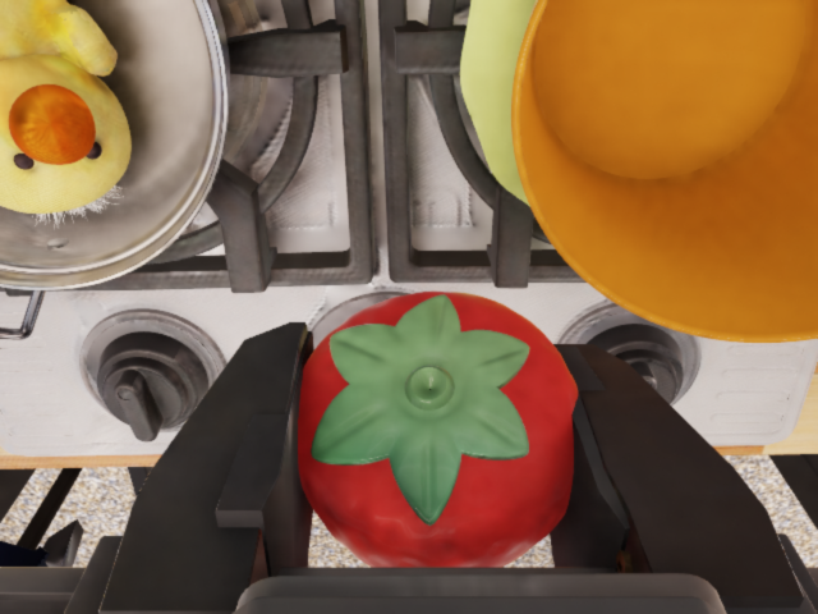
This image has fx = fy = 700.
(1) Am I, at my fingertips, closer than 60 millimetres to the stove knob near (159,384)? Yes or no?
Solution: No.
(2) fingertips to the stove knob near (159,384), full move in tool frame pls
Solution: Left: 83 millimetres, down: 64 millimetres, forward: 91 millimetres.
